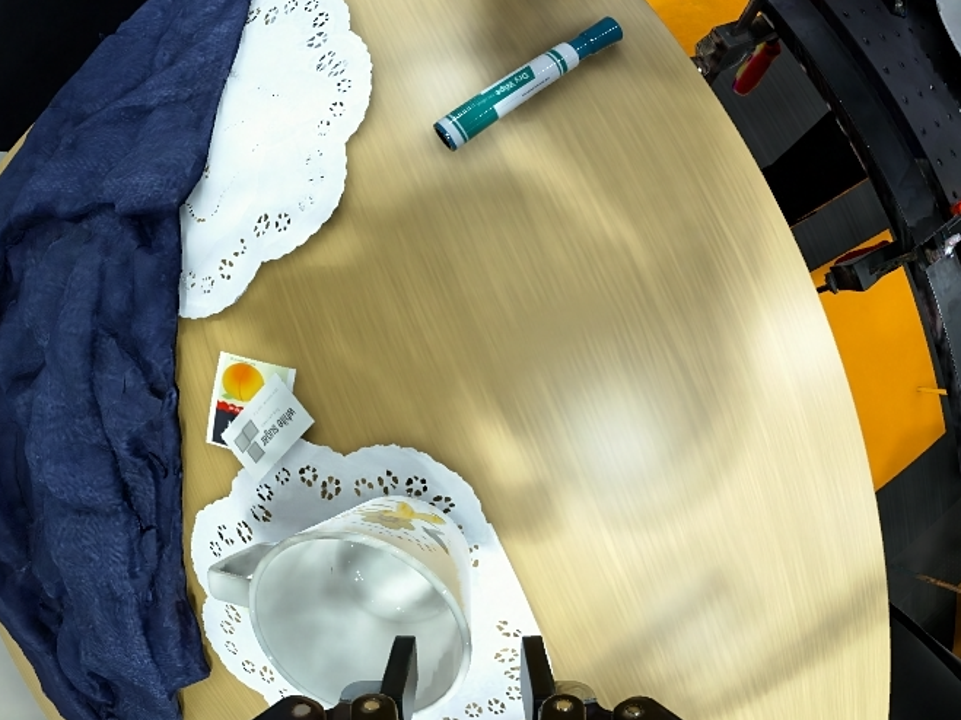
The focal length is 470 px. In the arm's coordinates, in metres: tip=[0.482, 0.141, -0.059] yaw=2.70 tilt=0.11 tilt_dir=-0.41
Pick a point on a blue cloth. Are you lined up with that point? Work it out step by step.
Blue cloth: pixel (92, 331)
Spot straight below the gripper: (471, 643)
Gap right in the picture ~ -0.247 m
Gap up in the picture ~ 0.122 m
Picture right, in the arm's axes = (cos(yaw), sin(yaw)) = (cos(2.70), sin(2.70)) = (-0.904, 0.427)
Picture up, in the arm's axes = (-sin(yaw), cos(yaw)) = (-0.427, -0.904)
Move = gap right * picture right + gap up * picture up = -0.247 * (-0.904, 0.427) + 0.122 * (-0.427, -0.904) = (0.171, -0.216) m
New position = tip + move = (0.482, 0.141) + (0.171, -0.216) = (0.653, -0.075) m
Distance to move = sqrt(0.171**2 + (-0.216)**2) = 0.275 m
Lined up (within 0.02 m)? 0.275 >= 0.02, so no
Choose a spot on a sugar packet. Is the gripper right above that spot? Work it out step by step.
Sugar packet: pixel (257, 424)
Spot straight below the gripper: (471, 643)
Gap right in the picture ~ -0.134 m
Gap up in the picture ~ 0.070 m
Picture right, in the arm's axes = (cos(yaw), sin(yaw)) = (cos(2.70), sin(2.70)) = (-0.904, 0.427)
Picture up, in the arm's axes = (-sin(yaw), cos(yaw)) = (-0.427, -0.904)
Move = gap right * picture right + gap up * picture up = -0.134 * (-0.904, 0.427) + 0.070 * (-0.427, -0.904) = (0.091, -0.120) m
New position = tip + move = (0.482, 0.141) + (0.091, -0.120) = (0.573, 0.021) m
Distance to move = sqrt(0.091**2 + (-0.120)**2) = 0.151 m
Lined up (within 0.02 m)? 0.151 >= 0.02, so no
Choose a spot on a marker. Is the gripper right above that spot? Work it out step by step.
Marker: pixel (481, 105)
Spot straight below the gripper: (471, 643)
Gap right in the picture ~ -0.002 m
Gap up in the picture ~ 0.245 m
Picture right, in the arm's axes = (cos(yaw), sin(yaw)) = (cos(2.70), sin(2.70)) = (-0.904, 0.427)
Picture up, in the arm's axes = (-sin(yaw), cos(yaw)) = (-0.427, -0.904)
Move = gap right * picture right + gap up * picture up = -0.002 * (-0.904, 0.427) + 0.245 * (-0.427, -0.904) = (-0.103, -0.222) m
New position = tip + move = (0.482, 0.141) + (-0.103, -0.222) = (0.379, -0.081) m
Distance to move = sqrt((-0.103)**2 + (-0.222)**2) = 0.245 m
Lined up (within 0.02 m)? 0.245 >= 0.02, so no
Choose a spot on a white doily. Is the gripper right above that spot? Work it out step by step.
White doily: pixel (273, 177)
Spot straight below the gripper: (471, 643)
Gap right in the picture ~ -0.133 m
Gap up in the picture ~ 0.220 m
Picture right, in the arm's axes = (cos(yaw), sin(yaw)) = (cos(2.70), sin(2.70)) = (-0.904, 0.427)
Picture up, in the arm's axes = (-sin(yaw), cos(yaw)) = (-0.427, -0.904)
Move = gap right * picture right + gap up * picture up = -0.133 * (-0.904, 0.427) + 0.220 * (-0.427, -0.904) = (0.026, -0.256) m
New position = tip + move = (0.482, 0.141) + (0.026, -0.256) = (0.508, -0.115) m
Distance to move = sqrt(0.026**2 + (-0.256)**2) = 0.257 m
Lined up (within 0.02 m)? 0.257 >= 0.02, so no
